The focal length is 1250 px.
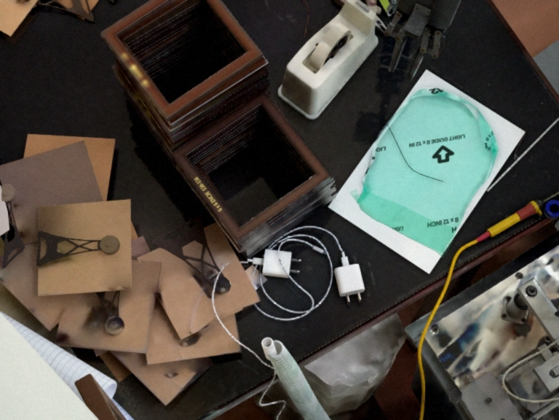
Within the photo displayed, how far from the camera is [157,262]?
2.017m

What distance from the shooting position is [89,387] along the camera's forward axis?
45.97 inches

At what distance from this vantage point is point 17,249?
6.719ft

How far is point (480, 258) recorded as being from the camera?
210.0 cm

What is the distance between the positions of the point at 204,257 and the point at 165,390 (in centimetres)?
22.5

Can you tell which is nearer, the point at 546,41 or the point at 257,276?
the point at 257,276

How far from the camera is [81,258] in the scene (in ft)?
6.618

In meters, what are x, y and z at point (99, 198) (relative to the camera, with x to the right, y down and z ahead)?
(-0.299, -0.019, 2.077)

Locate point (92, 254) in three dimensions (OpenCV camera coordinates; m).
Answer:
(-0.301, 0.072, 2.018)

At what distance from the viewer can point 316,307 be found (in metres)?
2.069

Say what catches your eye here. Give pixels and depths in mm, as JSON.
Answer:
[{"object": "white teal sheet", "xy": [401, 204], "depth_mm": 2122}, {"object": "white charging cable", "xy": [326, 252], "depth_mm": 2092}]

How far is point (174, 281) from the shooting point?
2023 mm

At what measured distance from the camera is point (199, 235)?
6.768 ft

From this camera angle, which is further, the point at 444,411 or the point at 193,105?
the point at 444,411

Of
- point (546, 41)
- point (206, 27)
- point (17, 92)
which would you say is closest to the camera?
point (206, 27)

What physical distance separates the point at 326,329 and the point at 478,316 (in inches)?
10.19

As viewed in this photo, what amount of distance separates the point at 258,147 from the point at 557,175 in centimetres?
51.4

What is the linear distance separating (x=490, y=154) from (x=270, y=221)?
0.446m
